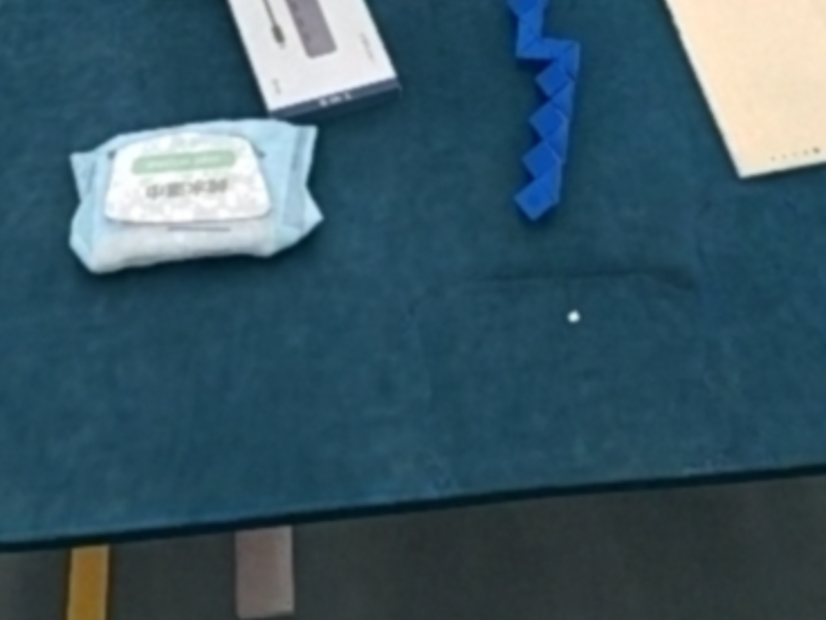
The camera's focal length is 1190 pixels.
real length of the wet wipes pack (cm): 17.5
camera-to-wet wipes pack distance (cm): 90.0
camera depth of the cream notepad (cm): 104.0
